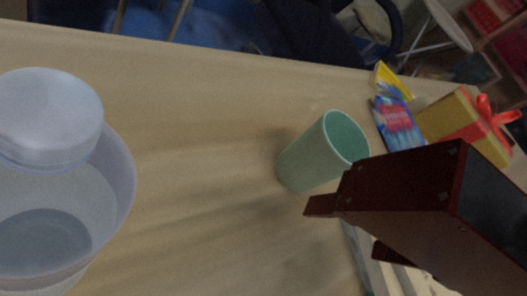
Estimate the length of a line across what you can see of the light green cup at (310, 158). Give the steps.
Physical span ≈ 12.2 cm
Opposite edges: (280, 180), (359, 126)
Span in pixels = √((359 - 280)² + (180 - 126)²) = 96 px
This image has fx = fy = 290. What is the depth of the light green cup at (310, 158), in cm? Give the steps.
Depth = focal length · physical span / span in pixels = 290 · 12.2 / 96 = 36.9 cm
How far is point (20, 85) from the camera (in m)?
0.075
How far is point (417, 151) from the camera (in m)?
0.176
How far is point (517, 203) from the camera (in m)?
0.165
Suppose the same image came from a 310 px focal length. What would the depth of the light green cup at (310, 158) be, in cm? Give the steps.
Depth = focal length · physical span / span in pixels = 310 · 12.2 / 96 = 39.4 cm
